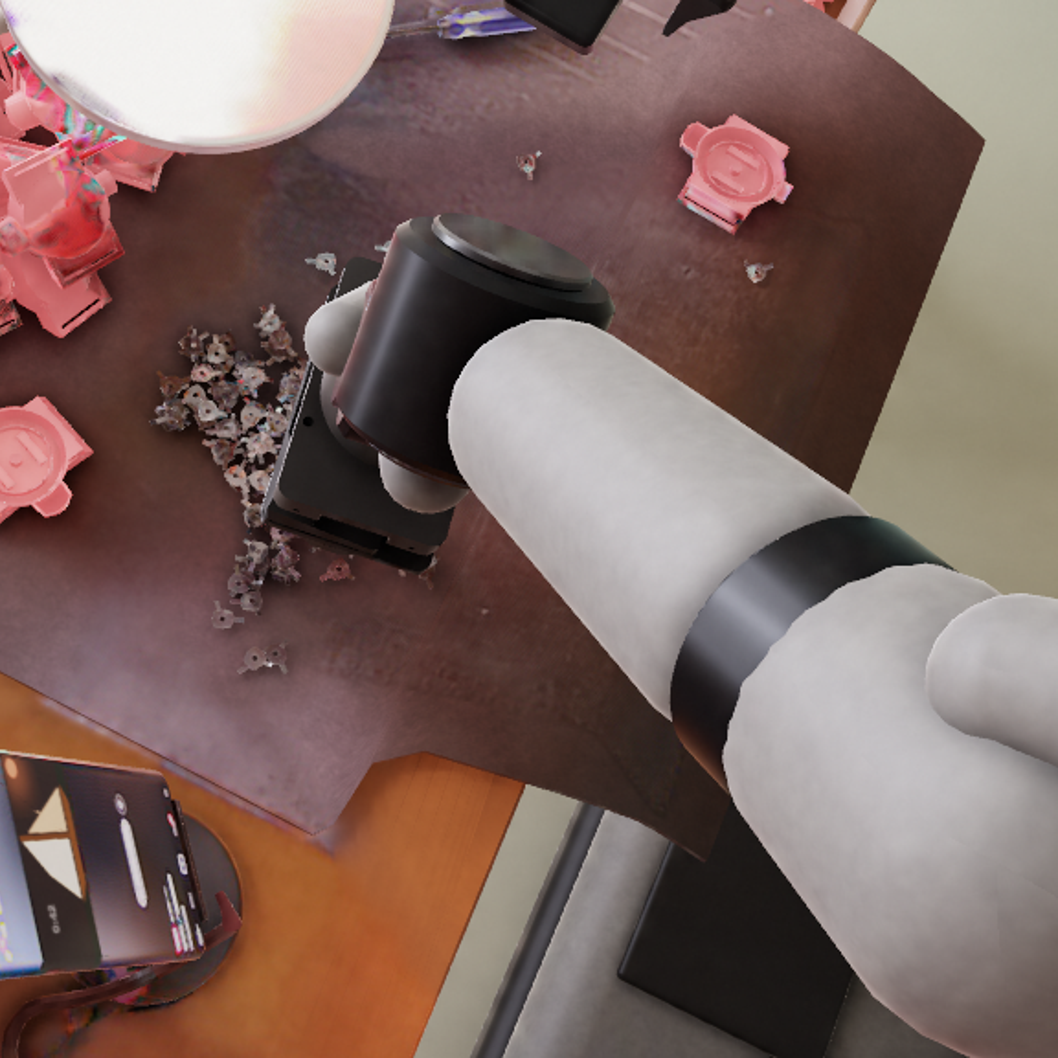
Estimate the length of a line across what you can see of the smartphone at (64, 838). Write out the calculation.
True size ≈ 7.3 cm
Edge pixels: (49, 757), (90, 969)
Size in pixels = √((90 - 49)² + (969 - 757)²) = 216 px
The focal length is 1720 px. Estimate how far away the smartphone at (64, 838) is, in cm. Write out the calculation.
Distance = focal length × true size / size in pixels = 1720 × 7.3 / 216 = 58.1 cm
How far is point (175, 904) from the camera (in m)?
0.645
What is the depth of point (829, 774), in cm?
30.4
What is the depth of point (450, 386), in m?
0.452
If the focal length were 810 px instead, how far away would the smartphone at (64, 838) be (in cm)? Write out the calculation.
Distance = focal length × true size / size in pixels = 810 × 7.3 / 216 = 27.4 cm
